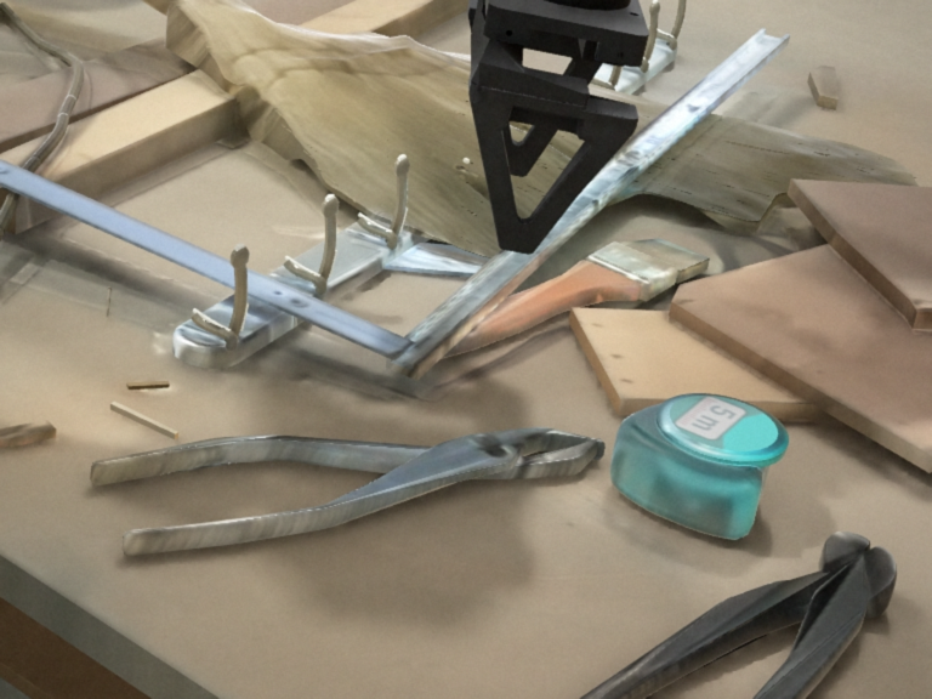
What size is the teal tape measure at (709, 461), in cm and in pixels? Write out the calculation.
Actual size ≈ 6.4 cm
Endpoints: (622, 421), (764, 487)
Apparent size = √((764 - 622)² + (487 - 421)²) = 157 px
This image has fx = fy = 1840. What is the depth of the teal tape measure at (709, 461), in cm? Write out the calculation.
Depth = focal length × actual size / apparent size = 1840 × 6.4 / 157 = 75.0 cm
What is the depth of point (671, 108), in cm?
110.3
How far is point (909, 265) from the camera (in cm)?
95.5
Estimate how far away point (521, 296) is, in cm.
89.0
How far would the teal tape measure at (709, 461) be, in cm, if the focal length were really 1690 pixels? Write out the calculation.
Depth = focal length × actual size / apparent size = 1690 × 6.4 / 157 = 68.9 cm
